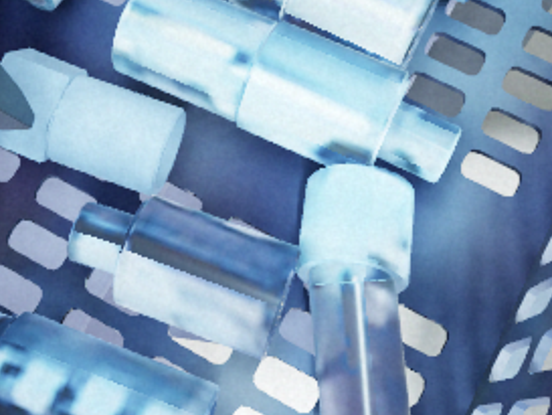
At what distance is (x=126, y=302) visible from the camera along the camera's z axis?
0.254 m

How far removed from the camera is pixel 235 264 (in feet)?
0.809

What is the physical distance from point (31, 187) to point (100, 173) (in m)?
0.029

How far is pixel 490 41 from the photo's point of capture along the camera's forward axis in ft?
0.986

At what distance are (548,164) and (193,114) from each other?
0.364ft

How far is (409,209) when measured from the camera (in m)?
0.260

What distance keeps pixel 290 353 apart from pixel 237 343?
0.026m

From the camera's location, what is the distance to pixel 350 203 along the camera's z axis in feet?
0.828

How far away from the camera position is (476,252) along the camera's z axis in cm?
28.2

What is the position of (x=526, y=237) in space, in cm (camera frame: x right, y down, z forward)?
(7.4, 0.9, 28.4)

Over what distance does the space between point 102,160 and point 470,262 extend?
0.113m

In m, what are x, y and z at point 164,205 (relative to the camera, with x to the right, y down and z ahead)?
(-0.031, -0.001, 0.256)

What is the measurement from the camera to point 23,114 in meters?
0.221

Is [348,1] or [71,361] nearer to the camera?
[71,361]

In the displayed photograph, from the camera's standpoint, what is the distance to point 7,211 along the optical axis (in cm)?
28.1

